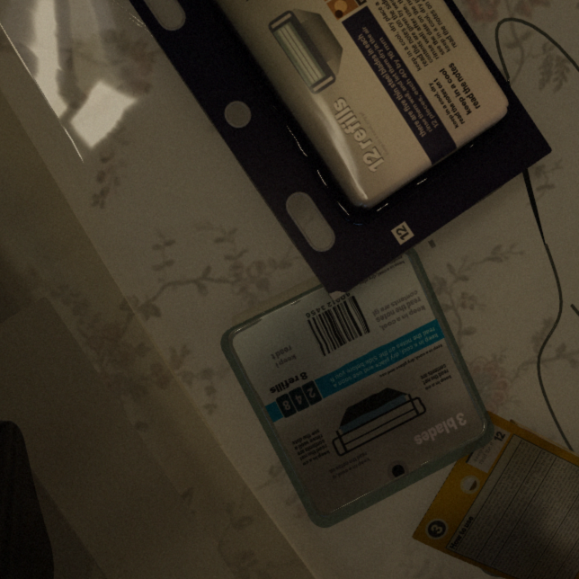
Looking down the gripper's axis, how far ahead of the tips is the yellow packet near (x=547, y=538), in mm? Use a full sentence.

For the fingertips to be even with the yellow packet near (x=547, y=538), the arm must advance 311 millimetres.

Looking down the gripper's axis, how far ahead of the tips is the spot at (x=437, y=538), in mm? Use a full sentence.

For the fingertips to be even with the spot at (x=437, y=538), the arm must advance 298 millimetres.

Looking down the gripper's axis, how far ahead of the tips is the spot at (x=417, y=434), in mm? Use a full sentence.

For the fingertips to be even with the spot at (x=417, y=434), the arm must advance 299 millimetres.

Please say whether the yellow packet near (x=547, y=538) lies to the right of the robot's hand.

Yes

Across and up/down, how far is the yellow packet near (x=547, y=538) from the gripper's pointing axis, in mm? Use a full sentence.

In the tool frame, pointing the fingers straight at the yellow packet near (x=547, y=538) calls for a shift of 84 millimetres to the right and 299 millimetres down.

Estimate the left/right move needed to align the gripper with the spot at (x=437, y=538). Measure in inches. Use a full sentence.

Relative to the jaws, the side-to-side position of the spot at (x=437, y=538) is 0.9 inches to the right.

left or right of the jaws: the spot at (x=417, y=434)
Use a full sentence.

Compared with the jaws, the spot at (x=417, y=434) is off to the right.

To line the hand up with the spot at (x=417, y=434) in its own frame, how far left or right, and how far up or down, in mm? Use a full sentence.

The sideways and vertical offset from the gripper's axis to the spot at (x=417, y=434) is 11 millimetres to the right and 220 millimetres down.

